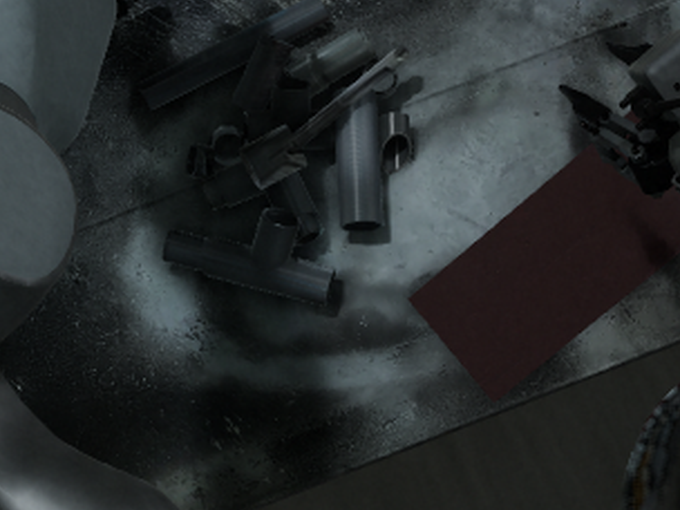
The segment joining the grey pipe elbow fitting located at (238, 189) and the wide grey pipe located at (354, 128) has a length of 0.1 metres.
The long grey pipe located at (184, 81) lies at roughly 1.6 metres from the camera.
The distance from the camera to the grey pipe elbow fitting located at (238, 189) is 1.6 metres.
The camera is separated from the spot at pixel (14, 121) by 1.0 metres.
